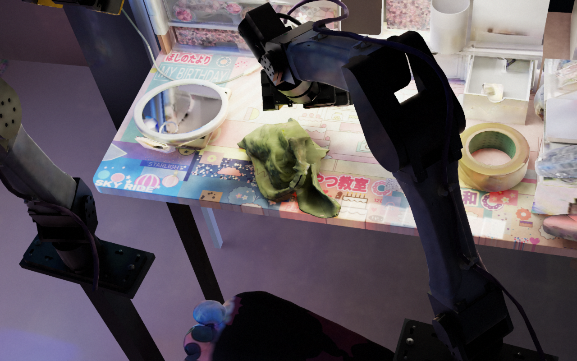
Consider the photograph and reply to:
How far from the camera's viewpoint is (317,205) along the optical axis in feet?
3.879

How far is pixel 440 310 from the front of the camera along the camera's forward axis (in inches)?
35.28

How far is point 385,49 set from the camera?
30.77 inches

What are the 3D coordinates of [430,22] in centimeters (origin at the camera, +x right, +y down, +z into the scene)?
(24.3, -27.0, 123.6)

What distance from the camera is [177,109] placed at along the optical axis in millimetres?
1305

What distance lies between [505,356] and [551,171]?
0.282m

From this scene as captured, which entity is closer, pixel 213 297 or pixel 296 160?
pixel 296 160

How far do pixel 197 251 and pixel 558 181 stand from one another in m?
0.824

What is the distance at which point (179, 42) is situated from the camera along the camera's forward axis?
58.35 inches

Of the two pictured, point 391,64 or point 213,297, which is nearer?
point 391,64

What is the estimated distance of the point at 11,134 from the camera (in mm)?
863

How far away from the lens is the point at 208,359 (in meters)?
1.304

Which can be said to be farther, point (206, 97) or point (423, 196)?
point (206, 97)

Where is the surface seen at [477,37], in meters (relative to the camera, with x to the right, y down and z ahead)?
(0.330, -0.250, 1.266)

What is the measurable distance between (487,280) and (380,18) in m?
0.591

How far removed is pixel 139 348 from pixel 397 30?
76.1 cm

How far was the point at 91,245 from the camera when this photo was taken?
3.417ft
